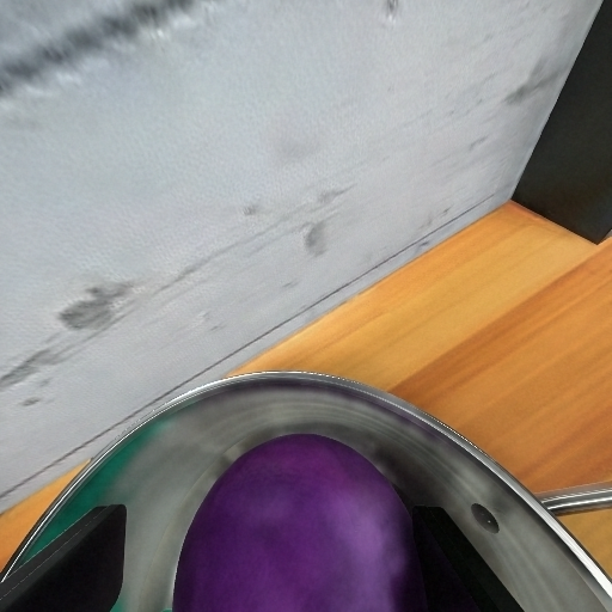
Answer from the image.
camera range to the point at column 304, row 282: 5 inches
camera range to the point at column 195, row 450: 4 inches
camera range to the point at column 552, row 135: 5 inches
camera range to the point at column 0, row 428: 4 inches
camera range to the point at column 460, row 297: 5 inches
